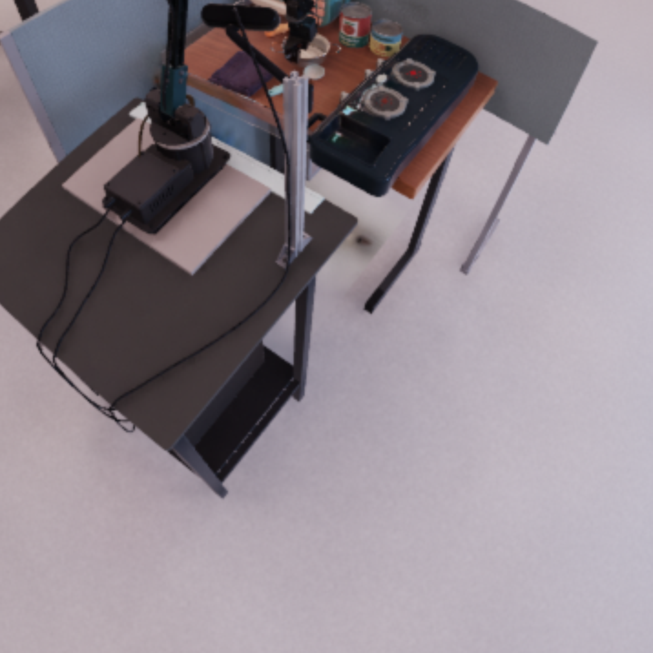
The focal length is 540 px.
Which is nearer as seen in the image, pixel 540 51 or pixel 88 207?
pixel 88 207

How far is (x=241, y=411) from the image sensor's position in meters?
1.277

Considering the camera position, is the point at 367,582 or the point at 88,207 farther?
the point at 367,582

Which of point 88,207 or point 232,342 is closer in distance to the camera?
point 232,342

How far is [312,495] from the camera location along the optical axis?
1.376 m

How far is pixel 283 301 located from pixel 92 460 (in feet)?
2.941

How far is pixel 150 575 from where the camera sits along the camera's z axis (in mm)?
1251

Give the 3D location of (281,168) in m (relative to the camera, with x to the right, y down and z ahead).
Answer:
(-0.142, -0.524, 1.753)

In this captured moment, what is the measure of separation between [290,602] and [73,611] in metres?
0.576

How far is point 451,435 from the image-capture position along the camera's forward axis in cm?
146.8

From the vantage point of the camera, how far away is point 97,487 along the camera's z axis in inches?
52.49

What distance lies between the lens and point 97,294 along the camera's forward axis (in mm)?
792

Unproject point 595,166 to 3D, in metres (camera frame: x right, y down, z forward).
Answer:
(1.092, -0.630, 1.950)

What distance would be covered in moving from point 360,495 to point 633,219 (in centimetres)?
146.3

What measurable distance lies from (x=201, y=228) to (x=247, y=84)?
344 mm

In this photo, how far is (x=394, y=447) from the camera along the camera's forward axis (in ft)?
4.736

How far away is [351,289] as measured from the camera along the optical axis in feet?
5.372

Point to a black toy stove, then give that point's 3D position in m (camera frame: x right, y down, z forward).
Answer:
(367,115), at (0.078, -0.371, 0.914)
